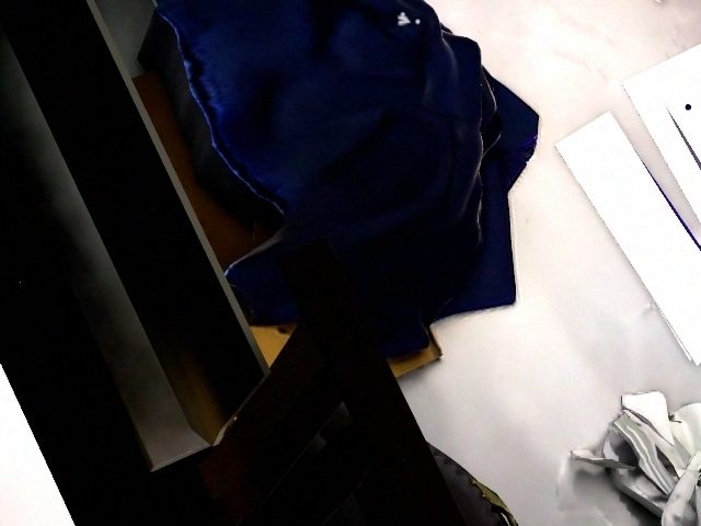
Input: Which one's nearer, the surface at (662, 125) or the surface at (440, 482)?
Output: surface at (440, 482)
Input: Tell me the distance between the surface at (434, 449) and the surface at (141, 87). Use feet. Just the number.
Output: 2.0
Input: Straight-line distance, the surface at (677, 106) to the surface at (374, 121)? Use feet. Just the number.
Output: 1.7
Input: From where this photo was taken, how far away is the surface at (305, 56)? Use feet. Just the number.
Output: 11.5
Input: Looking at this photo, what's the depth of the surface at (677, 106)? Use feet. Just the number.
Output: 12.5
Input: What's the z-distance of the surface at (141, 87) from the camera? Use feet. Just the number.
Output: 11.9
Input: Guess how far the surface at (434, 449) is from the lens. Use feet. Just the number.
Output: 11.4
Input: what's the real distance the surface at (305, 56) to the surface at (440, 482)
Use feet. Just the number.
Output: 3.5
